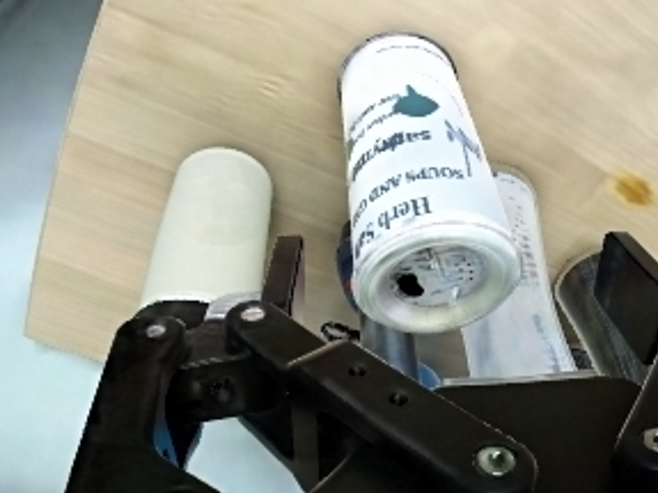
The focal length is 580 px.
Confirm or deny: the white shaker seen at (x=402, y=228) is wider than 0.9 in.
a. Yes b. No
a
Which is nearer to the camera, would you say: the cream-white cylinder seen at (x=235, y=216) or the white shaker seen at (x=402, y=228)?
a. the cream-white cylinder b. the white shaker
b
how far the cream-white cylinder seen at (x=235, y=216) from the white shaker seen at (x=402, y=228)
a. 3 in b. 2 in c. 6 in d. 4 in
d
